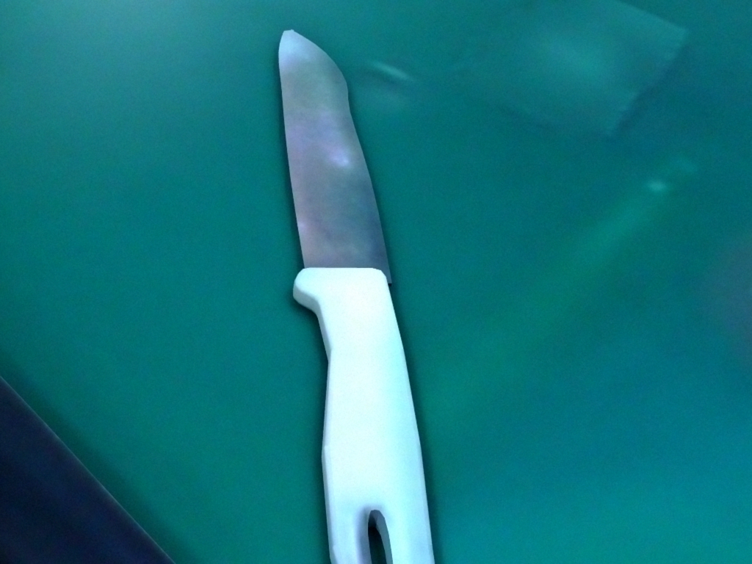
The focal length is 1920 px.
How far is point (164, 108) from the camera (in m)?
0.460
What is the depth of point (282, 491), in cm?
38.4
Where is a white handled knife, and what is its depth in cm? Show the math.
Position in the image: (348, 284)
Endpoints: (301, 305), (389, 292)
Span in pixels = √((389 - 301)² + (305 - 292)²) = 89 px
Actual span ≈ 2.0 cm
Depth = focal length · actual span / span in pixels = 1920 · 2.0 / 89 = 43.1 cm
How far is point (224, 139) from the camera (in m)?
0.455
